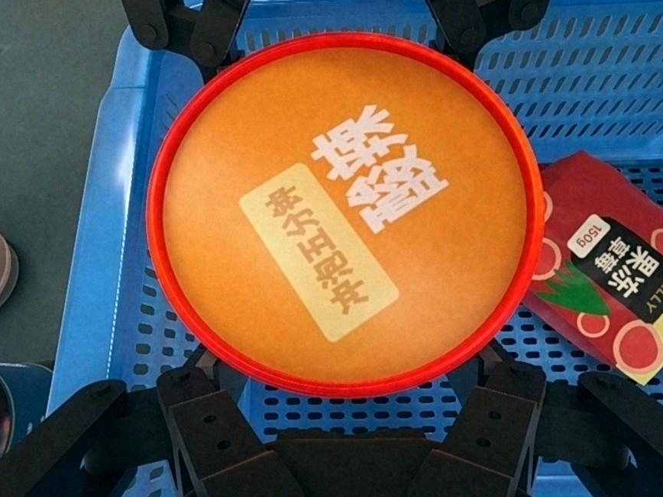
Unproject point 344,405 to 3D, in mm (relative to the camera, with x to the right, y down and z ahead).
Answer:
(7, 85, 222)

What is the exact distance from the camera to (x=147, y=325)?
0.798 feet

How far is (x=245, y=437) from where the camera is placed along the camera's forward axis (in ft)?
0.245

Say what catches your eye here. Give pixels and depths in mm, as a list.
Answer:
- red pouch (631, 230): 214 mm

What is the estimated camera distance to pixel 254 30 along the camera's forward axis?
19.0 cm

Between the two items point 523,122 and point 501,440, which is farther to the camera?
point 523,122

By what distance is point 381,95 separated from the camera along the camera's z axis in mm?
134

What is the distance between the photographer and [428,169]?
126 millimetres

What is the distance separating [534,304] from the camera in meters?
0.226

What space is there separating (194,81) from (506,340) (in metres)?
0.220

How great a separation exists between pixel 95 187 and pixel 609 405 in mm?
173

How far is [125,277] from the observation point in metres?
0.145

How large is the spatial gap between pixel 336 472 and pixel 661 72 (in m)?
0.257

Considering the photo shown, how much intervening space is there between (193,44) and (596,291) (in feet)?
0.712

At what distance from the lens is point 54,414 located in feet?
0.300

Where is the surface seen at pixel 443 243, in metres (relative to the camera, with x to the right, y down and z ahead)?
(0.032, -0.002, 0.119)

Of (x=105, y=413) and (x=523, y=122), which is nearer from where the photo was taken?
(x=105, y=413)

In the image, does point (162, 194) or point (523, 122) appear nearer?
point (162, 194)
